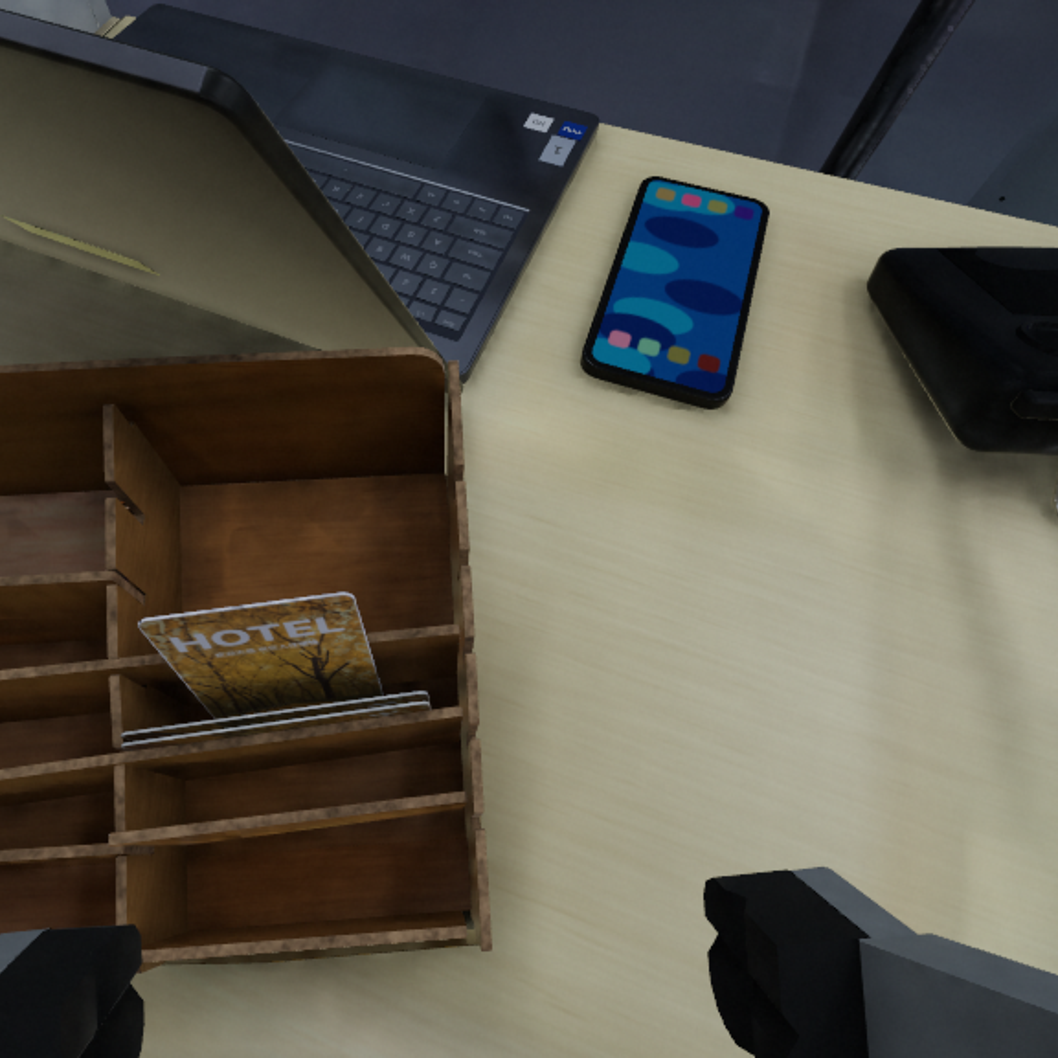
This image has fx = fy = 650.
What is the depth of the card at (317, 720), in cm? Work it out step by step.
Real size ≈ 8.5 cm
Endpoints: (123, 747), (429, 705)
Size in the image = √((429 - 123)² + (747 - 705)²) = 309 px
Distance = focal length × real size / size in the image = 650 × 8.5 / 309 = 17.9 cm
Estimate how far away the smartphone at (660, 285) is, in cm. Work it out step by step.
Real size ≈ 8.0 cm
Endpoints: (609, 273), (749, 308)
Size in the image = √((749 - 609)² + (308 - 273)²) = 144 px
Distance = focal length × real size / size in the image = 650 × 8.0 / 144 = 36.1 cm
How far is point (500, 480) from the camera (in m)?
0.322
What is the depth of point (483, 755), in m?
0.264
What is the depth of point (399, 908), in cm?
22.3
